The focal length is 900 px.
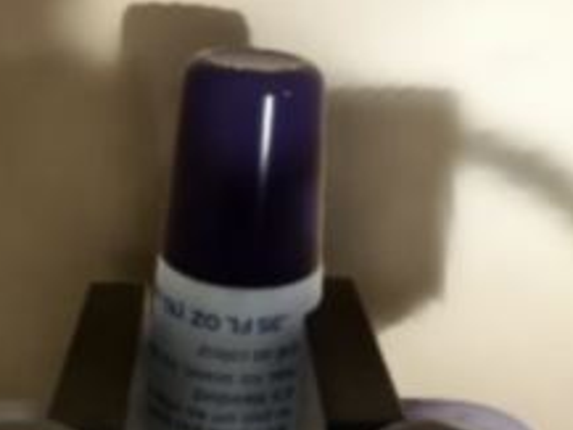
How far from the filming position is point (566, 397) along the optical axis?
132mm

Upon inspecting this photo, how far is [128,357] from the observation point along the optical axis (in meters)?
0.086

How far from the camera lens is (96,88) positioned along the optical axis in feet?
0.369

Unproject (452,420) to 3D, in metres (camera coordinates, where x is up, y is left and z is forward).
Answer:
(-0.019, -0.015, 0.082)

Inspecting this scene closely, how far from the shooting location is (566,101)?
11.8 cm

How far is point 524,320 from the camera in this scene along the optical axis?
5.01 inches

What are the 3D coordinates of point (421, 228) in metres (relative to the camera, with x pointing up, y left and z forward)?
(-0.002, -0.018, 0.122)

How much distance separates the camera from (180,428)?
101 mm

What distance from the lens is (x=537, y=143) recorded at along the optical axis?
0.393ft

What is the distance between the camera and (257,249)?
9.1 cm

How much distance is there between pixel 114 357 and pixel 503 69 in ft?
0.203

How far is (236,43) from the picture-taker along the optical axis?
0.369 ft

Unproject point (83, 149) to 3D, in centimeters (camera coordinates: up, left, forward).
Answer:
(0.8, 2.6, 11.5)
